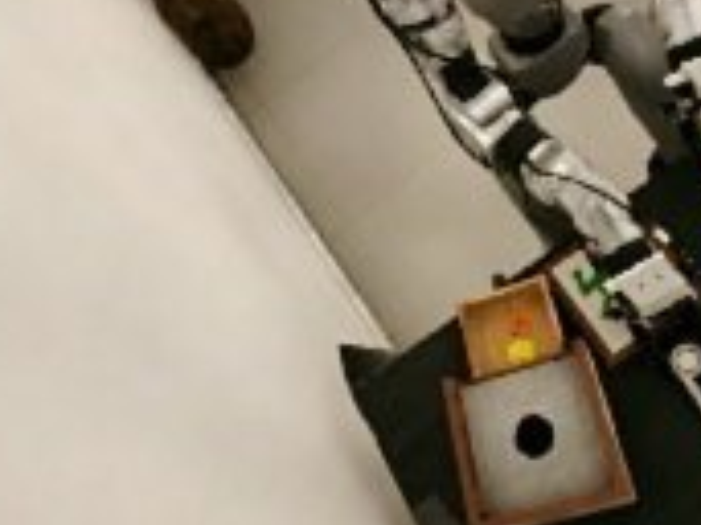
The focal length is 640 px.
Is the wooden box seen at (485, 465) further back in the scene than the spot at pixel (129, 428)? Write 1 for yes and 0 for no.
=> 1
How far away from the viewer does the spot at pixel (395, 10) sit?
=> 625 mm
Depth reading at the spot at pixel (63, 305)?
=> 533 mm
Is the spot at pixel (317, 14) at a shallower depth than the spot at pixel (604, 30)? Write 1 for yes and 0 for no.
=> 0
